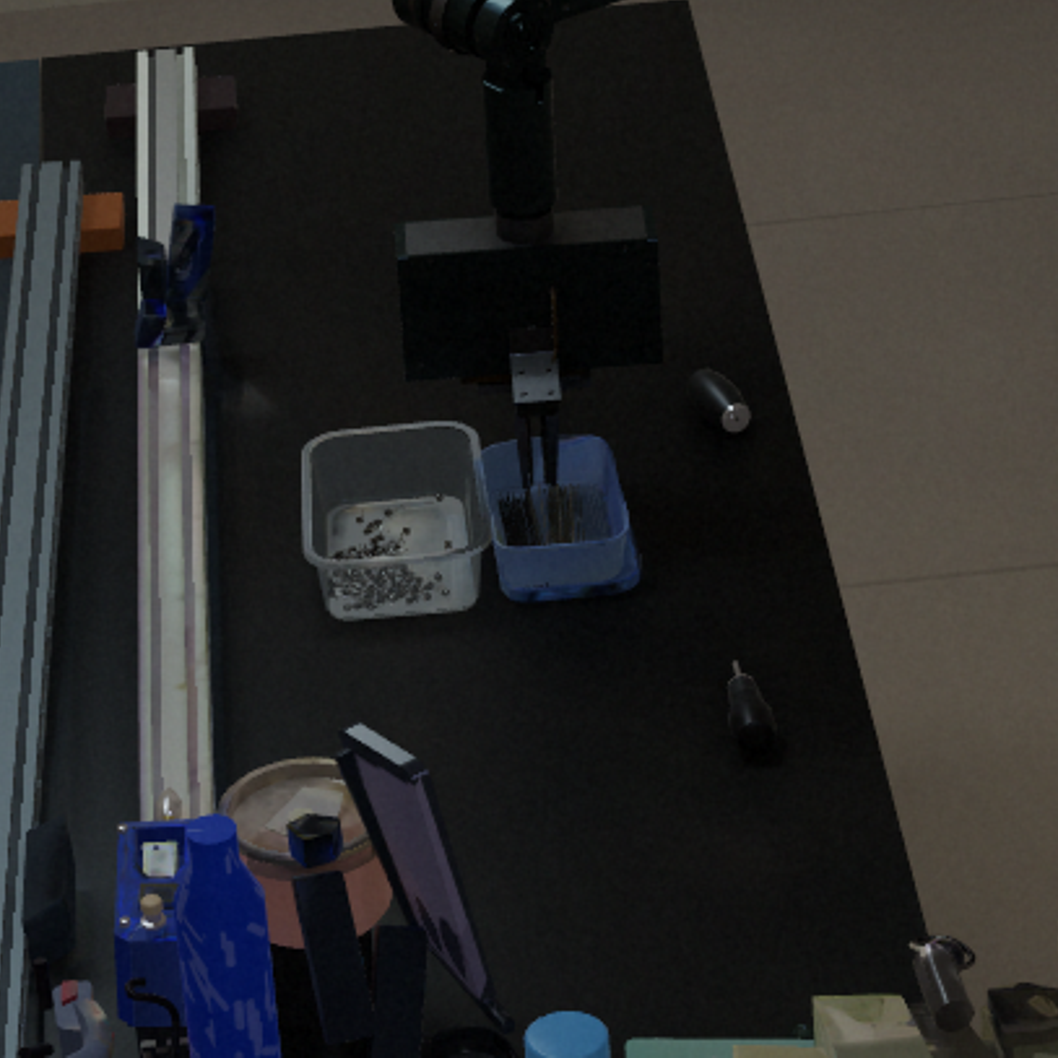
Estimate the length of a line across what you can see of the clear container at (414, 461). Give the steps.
Physical size: about 10.8 cm
Opposite edges: (301, 528), (488, 512)
Apparent size = sqrt((488 - 301)^2 + (528 - 512)^2) = 188 px
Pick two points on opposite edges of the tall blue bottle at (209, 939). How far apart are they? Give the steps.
Physical size: about 4.3 cm
Opposite edges: (177, 943), (267, 933)
Apparent size = sqrt((267 - 177)^2 + (943 - 933)^2) = 91 px
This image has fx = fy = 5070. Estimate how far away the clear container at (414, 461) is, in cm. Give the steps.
Distance from the camera = focal length * physical size / apparent size = 5070 * 10.8 / 188 = 291.3 cm
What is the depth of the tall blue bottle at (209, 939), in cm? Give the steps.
Distance from the camera = focal length * physical size / apparent size = 5070 * 4.3 / 91 = 239.6 cm
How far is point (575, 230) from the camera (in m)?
2.93
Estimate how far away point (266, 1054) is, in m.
2.44
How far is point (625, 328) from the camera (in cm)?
294.6
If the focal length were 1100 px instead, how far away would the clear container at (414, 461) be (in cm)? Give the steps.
Distance from the camera = focal length * physical size / apparent size = 1100 * 10.8 / 188 = 63.2 cm
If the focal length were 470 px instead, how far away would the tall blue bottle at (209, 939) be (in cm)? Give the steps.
Distance from the camera = focal length * physical size / apparent size = 470 * 4.3 / 91 = 22.2 cm
